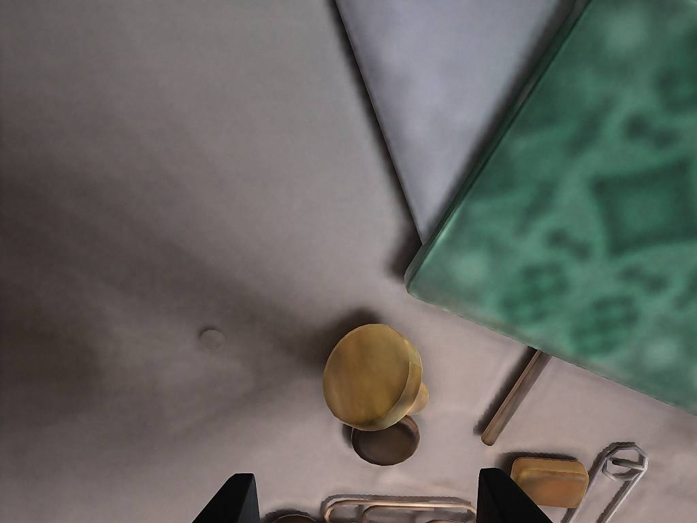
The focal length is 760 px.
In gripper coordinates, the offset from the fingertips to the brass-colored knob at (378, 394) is 0.002 m right, 0.005 m up and 0.018 m forward.
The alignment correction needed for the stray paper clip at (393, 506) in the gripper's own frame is 0.006 m right and 0.032 m down.
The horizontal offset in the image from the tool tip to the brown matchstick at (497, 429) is 0.025 m right.
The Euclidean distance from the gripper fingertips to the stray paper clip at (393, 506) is 0.045 m.
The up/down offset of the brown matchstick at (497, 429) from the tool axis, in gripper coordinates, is 0.012 m down.
